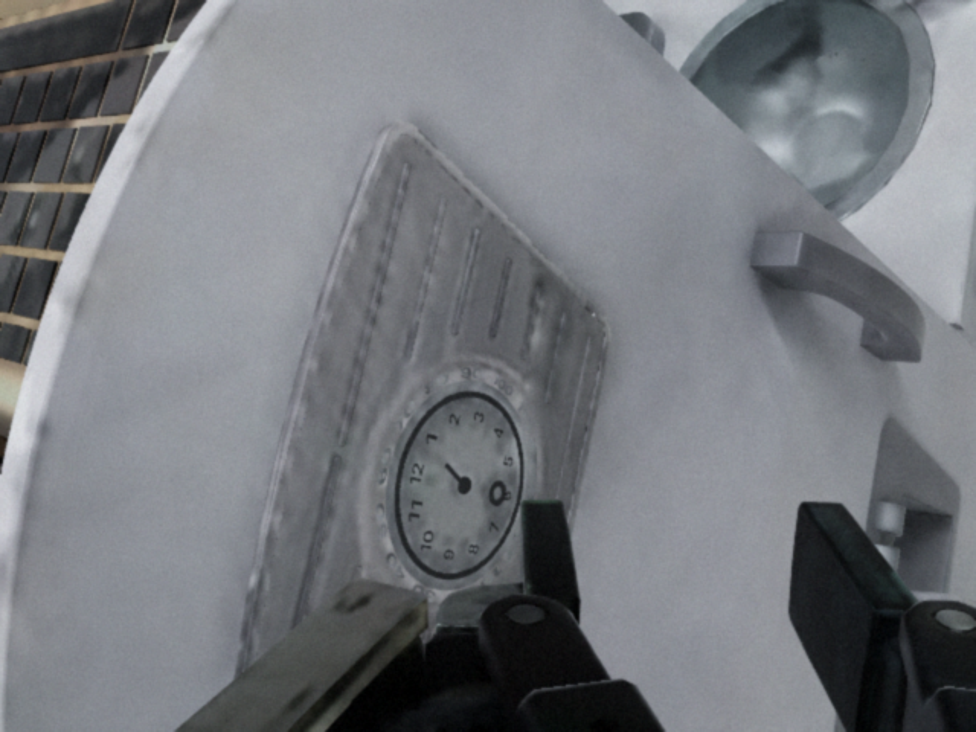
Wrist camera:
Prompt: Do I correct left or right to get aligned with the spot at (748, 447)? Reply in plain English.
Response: The lateral correction needed for the spot at (748, 447) is to the right.

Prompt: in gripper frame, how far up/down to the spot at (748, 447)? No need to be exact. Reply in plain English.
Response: The up/down move of the end effector in its own frame that lines it up with the spot at (748, 447) is 0.04 metres down.

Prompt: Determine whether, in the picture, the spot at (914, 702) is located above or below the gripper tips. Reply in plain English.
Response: In the picture, the spot at (914, 702) is below the gripper tips.

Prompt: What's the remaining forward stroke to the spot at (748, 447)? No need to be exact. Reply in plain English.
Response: The fingertips would draw even with the spot at (748, 447) after a forward move of 0.16 metres.

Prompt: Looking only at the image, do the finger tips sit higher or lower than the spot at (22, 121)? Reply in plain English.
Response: In the image, the finger tips appear lower than the spot at (22, 121).

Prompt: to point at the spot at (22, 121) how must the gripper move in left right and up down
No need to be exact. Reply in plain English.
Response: The in-plane displacement between the gripper axis and the spot at (22, 121) amounts to 0.18 metres left and 0.07 metres up.

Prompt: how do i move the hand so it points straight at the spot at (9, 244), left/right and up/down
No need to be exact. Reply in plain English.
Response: Pointing the fingers straight at the spot at (9, 244) calls for a shift of 0.17 metres left and 0.04 metres up.

